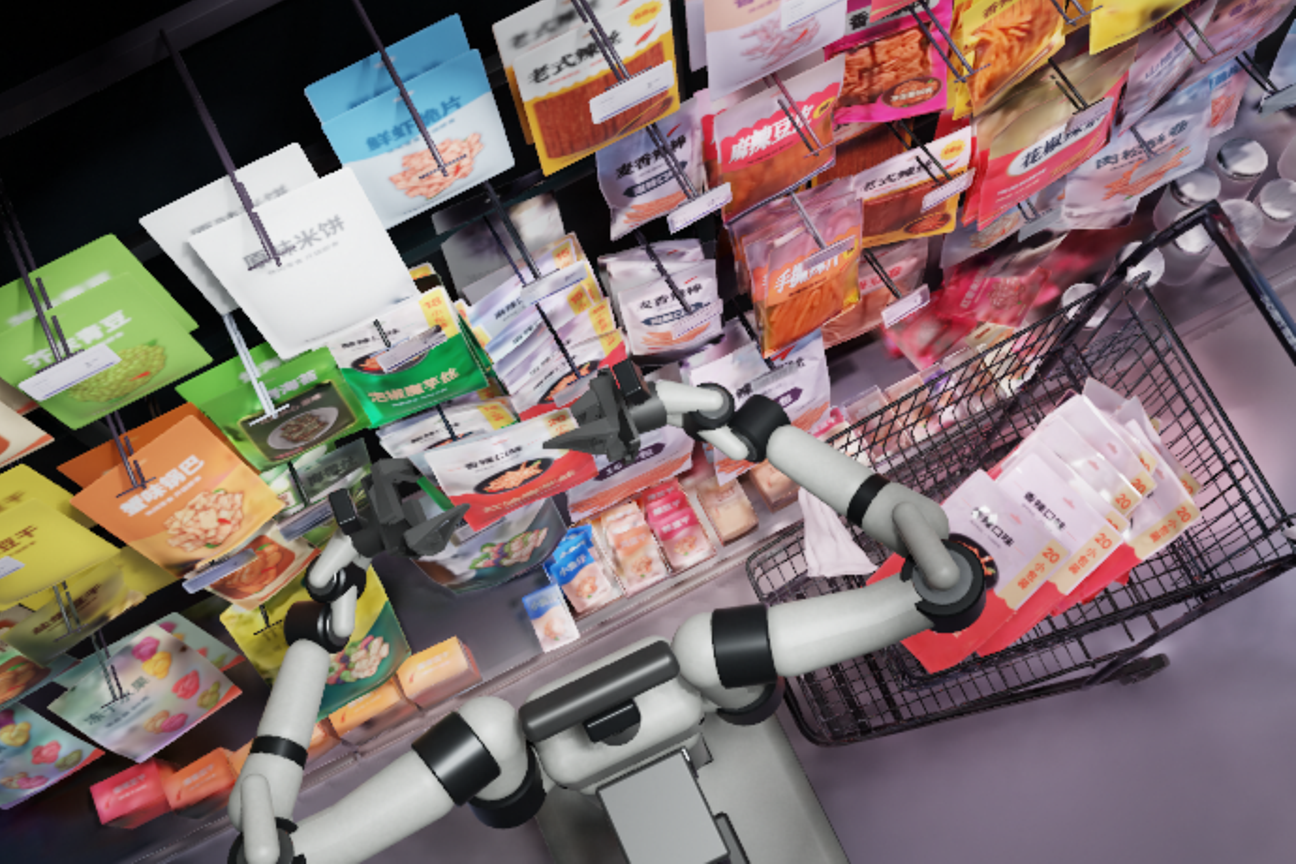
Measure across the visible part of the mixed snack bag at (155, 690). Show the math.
Actual size ≈ 20.9 cm
Opposite edges: (93, 739), (200, 655)
Size in pixels = √((200 − 93)² + (739 − 655)²) = 136 px
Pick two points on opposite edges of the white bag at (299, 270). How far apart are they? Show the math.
Actual size ≈ 17.0 cm
Opposite edges: (235, 300), (386, 231)
Size in pixels = √((386 − 235)² + (300 − 231)²) = 166 px
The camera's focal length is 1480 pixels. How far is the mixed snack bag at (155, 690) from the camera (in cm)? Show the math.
Depth = focal length × actual size ÷ size in pixels = 1480 × 20.9 ÷ 136 = 227.4 cm
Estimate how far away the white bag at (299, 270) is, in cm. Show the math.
Depth = focal length × actual size ÷ size in pixels = 1480 × 17.0 ÷ 166 = 151.6 cm
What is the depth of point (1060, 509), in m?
2.098
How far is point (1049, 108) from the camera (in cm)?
205.1
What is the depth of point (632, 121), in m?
1.589
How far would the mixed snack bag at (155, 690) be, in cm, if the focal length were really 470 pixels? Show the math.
Depth = focal length × actual size ÷ size in pixels = 470 × 20.9 ÷ 136 = 72.2 cm
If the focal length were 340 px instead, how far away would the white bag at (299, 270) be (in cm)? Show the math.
Depth = focal length × actual size ÷ size in pixels = 340 × 17.0 ÷ 166 = 34.8 cm
